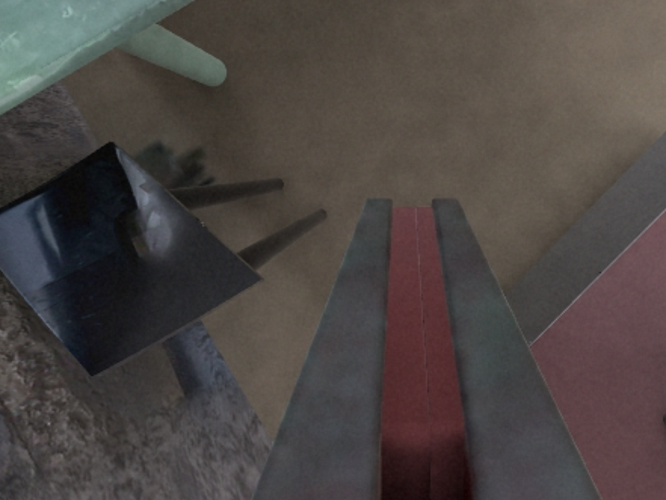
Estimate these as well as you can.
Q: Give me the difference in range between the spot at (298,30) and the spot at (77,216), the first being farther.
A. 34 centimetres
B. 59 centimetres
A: B
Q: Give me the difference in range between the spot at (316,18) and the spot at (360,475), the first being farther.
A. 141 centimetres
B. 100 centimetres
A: B
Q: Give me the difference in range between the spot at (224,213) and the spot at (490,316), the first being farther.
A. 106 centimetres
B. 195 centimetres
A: A
